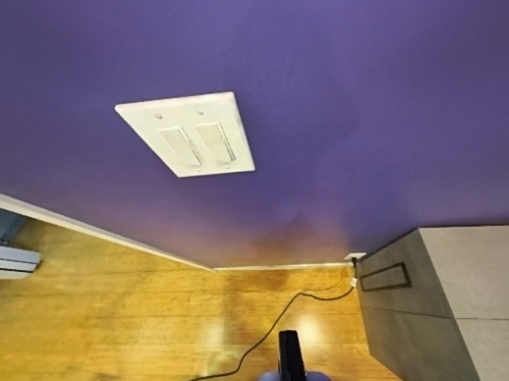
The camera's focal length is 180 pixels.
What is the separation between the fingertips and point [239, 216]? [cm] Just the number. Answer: 35.8
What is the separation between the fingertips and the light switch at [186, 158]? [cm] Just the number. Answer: 23.7
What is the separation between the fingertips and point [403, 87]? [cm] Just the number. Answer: 24.6
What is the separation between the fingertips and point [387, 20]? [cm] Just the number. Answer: 24.1
